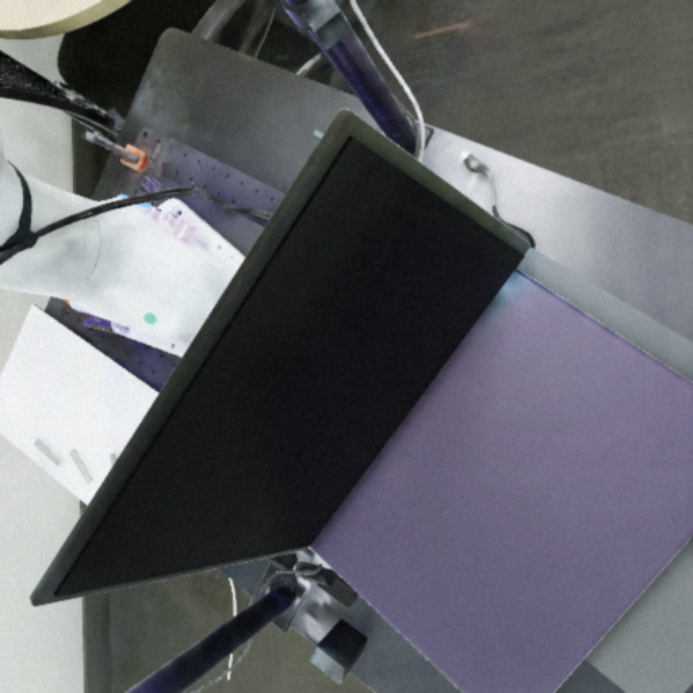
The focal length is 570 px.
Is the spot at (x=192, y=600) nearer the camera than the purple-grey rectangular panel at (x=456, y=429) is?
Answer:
No.
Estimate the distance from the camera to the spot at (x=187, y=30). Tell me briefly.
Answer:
1.155 m, roughly.
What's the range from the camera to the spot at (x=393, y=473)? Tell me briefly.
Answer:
Roughly 0.526 m from the viewpoint.
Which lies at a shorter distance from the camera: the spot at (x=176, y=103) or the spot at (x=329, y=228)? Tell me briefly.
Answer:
The spot at (x=329, y=228), by the look of it.
